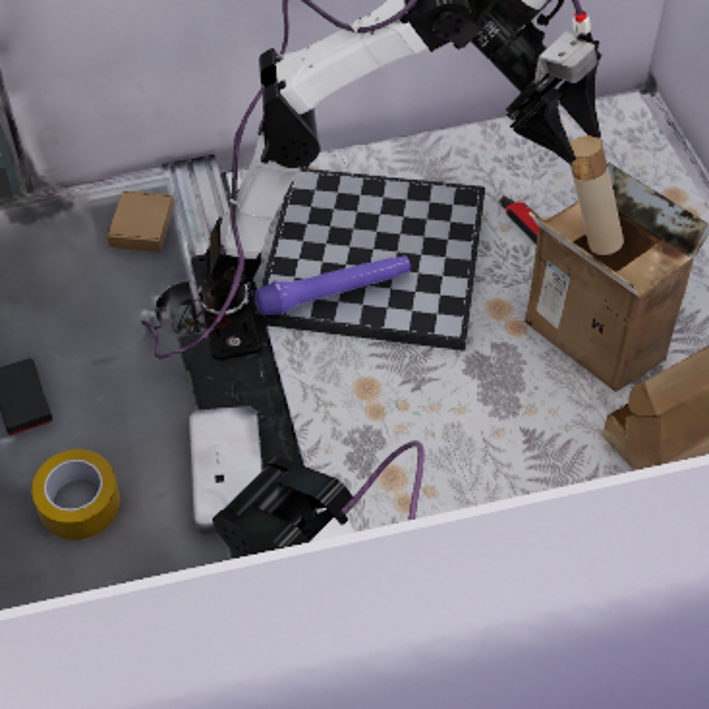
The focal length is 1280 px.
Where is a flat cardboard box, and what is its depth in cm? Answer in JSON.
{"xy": [141, 213], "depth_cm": 202.3}
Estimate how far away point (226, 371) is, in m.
1.847
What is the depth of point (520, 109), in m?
1.548
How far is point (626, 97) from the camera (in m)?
2.123
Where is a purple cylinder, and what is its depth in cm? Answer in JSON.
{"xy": [319, 286], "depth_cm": 185.7}
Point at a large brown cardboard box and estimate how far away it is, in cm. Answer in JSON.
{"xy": [623, 319], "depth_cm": 165.5}
